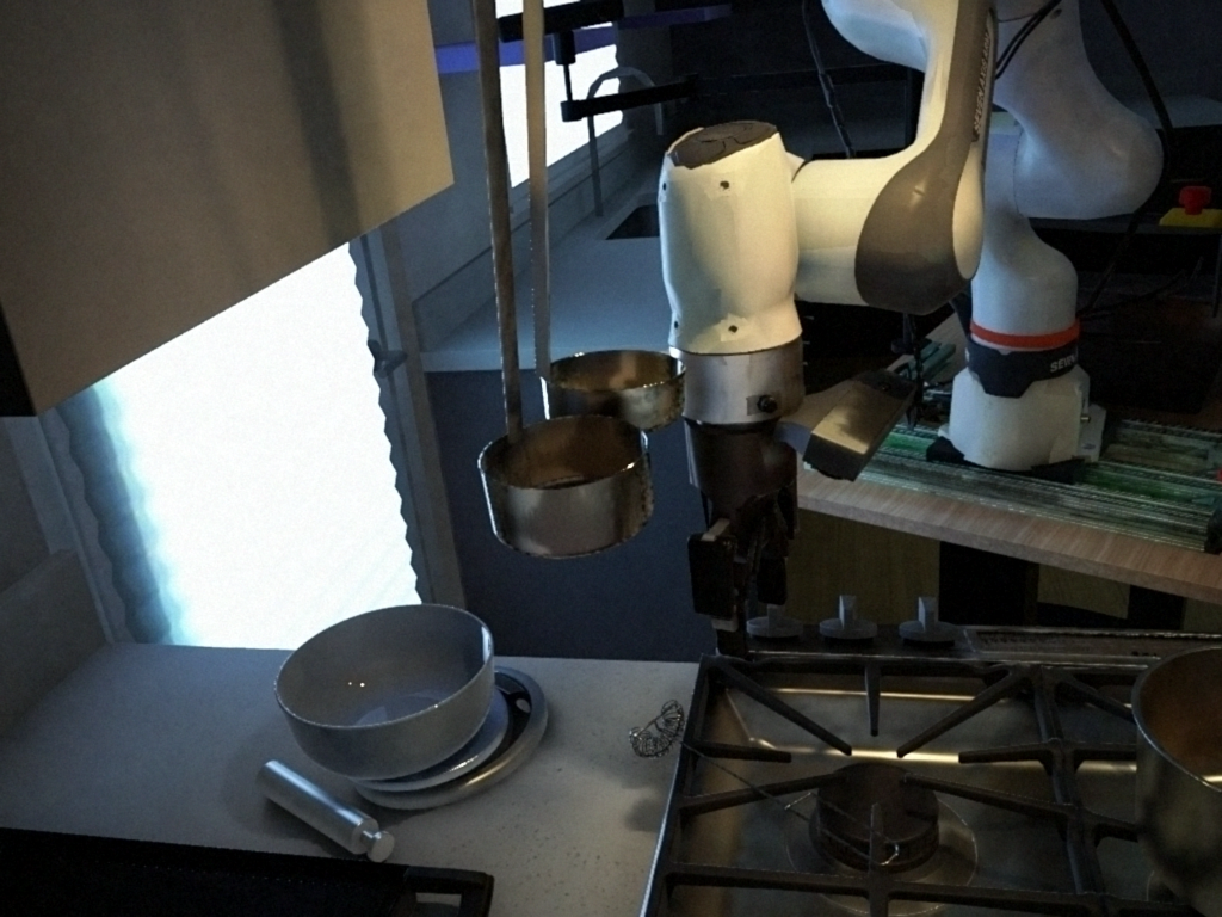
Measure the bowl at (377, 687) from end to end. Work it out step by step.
Real size: about 17.5 cm
Edges: (290, 731), (493, 650)
Apparent size = sqrt((493 - 290)^2 + (731 - 650)^2) = 219 px
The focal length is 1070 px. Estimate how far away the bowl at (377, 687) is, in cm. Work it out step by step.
Distance from the camera = focal length * real size / apparent size = 1070 * 17.5 / 219 = 85.5 cm
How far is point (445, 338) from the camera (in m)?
2.108
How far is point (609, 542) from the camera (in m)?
0.404
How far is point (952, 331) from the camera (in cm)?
180.9
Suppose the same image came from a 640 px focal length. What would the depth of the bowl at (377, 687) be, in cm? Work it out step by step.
Distance from the camera = focal length * real size / apparent size = 640 * 17.5 / 219 = 51.1 cm
